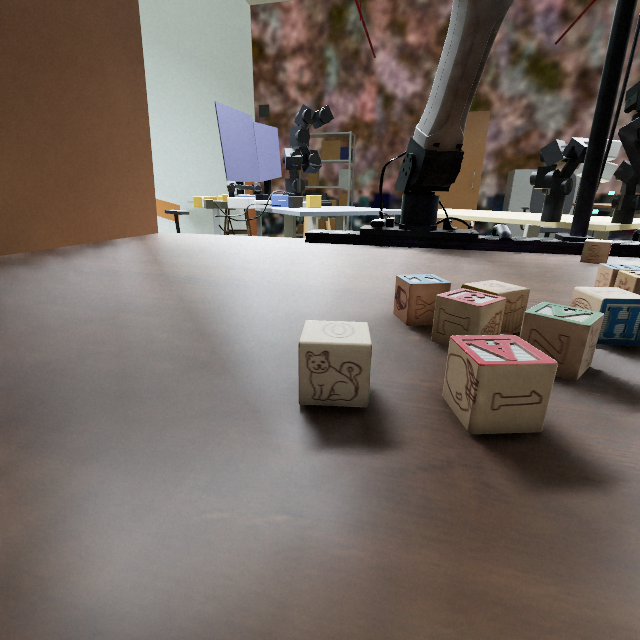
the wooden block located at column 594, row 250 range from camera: 50.1 centimeters
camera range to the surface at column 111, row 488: 11.5 centimeters
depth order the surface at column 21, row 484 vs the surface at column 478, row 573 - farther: the surface at column 21, row 484
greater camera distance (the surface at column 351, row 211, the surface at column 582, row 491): the surface at column 351, row 211
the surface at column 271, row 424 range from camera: 14.8 centimeters
